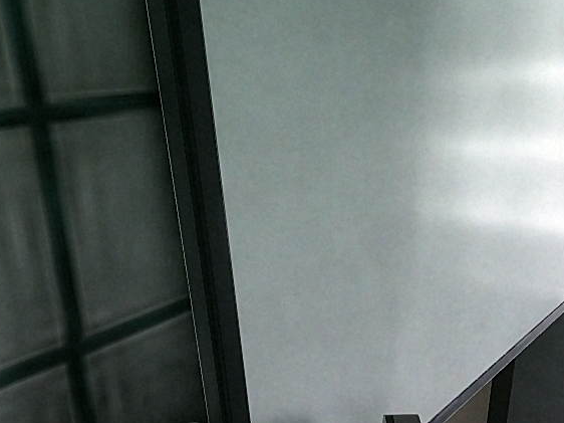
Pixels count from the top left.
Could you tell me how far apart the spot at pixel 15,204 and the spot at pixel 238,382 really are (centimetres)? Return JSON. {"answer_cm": 4}
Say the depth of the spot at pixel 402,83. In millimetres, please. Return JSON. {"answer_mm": 108}
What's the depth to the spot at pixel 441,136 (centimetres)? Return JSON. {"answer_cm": 12}
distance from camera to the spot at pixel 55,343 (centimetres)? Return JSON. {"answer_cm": 9}
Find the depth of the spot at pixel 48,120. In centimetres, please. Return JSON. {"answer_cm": 8}
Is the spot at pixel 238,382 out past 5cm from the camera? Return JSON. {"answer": true}
